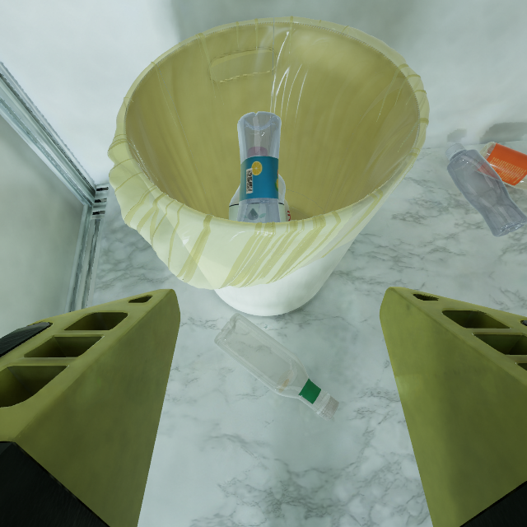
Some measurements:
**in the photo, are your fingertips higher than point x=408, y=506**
yes

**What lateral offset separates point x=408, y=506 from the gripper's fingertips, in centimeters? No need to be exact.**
right: 18 cm

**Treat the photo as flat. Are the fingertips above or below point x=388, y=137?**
below

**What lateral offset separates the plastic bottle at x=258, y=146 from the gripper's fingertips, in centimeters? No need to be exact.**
left: 1 cm

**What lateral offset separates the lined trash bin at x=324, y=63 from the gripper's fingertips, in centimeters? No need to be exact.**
right: 6 cm

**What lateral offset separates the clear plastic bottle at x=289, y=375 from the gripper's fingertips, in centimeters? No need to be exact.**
right: 3 cm

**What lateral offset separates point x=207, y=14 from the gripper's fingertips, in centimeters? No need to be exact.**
left: 8 cm

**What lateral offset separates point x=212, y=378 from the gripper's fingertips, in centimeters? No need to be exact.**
left: 8 cm

